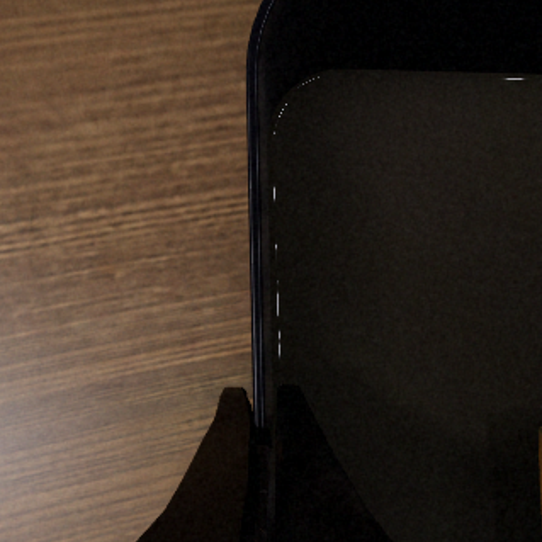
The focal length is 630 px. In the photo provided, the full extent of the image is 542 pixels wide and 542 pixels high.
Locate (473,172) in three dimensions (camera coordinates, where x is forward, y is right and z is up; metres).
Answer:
(0.130, 0.041, 0.020)

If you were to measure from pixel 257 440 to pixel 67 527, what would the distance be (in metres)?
0.121

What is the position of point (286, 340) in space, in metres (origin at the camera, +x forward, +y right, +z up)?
(0.121, 0.003, -0.014)

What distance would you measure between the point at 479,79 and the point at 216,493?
102 mm

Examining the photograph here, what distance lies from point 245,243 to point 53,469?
88mm

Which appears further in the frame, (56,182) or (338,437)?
(56,182)

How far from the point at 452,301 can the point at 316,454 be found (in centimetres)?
6.3

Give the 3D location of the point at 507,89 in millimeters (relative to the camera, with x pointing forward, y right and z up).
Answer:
(132, 48, 36)

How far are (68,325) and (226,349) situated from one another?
4.7 centimetres

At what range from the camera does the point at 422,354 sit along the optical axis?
126mm

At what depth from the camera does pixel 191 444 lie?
183mm

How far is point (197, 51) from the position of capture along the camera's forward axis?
196 millimetres

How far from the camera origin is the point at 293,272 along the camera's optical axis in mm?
122

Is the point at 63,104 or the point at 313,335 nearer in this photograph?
the point at 313,335

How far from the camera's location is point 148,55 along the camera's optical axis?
0.193 m

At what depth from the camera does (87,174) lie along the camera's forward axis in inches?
7.35

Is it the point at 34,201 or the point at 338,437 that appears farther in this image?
the point at 34,201

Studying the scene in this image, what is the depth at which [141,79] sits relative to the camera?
192mm

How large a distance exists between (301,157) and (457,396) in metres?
0.057

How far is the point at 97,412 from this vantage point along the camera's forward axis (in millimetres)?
180

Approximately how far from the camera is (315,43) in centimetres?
11.3
